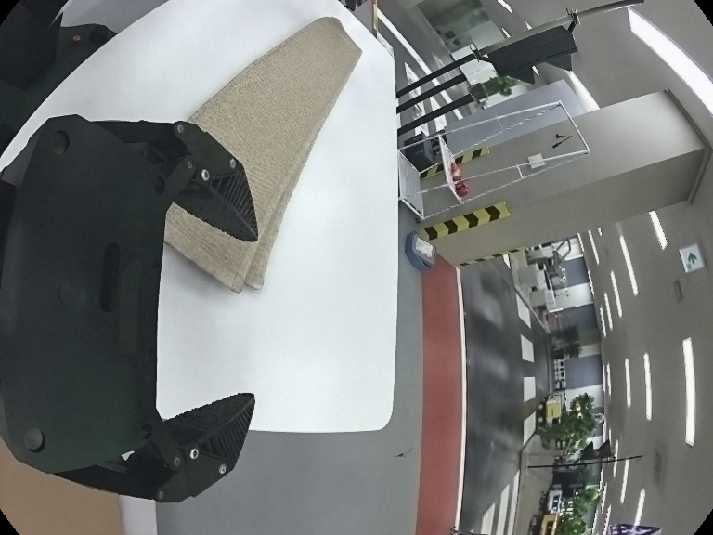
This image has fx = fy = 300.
Operator: Is the surface at column 382, row 529 or is the surface at column 61, row 113 the farther one from the camera?
Robot: the surface at column 382, row 529
Operator: Is the surface at column 251, row 41 or is the surface at column 160, row 238 the farther one from the camera?
Robot: the surface at column 251, row 41
Operator: Is the surface at column 261, row 143 or is the surface at column 342, row 533 the farther one from the camera?
Robot: the surface at column 342, row 533
Operator: what is distance between the surface at column 251, row 41 and the surface at column 261, row 143
I need it in cm.
Robot: approximately 23.7 cm
Operator: I'd like to know the distance between the surface at column 61, row 113 and the surface at column 278, row 248. I need it in cm.
Robot: approximately 30.8 cm
Operator: dist the surface at column 342, row 533 to the surface at column 160, row 238 (cm)?
Robot: approximately 178.0 cm
Operator: Need depth of the surface at column 278, row 248 from the camera. I need it in cm.
Robot: approximately 35.6 cm
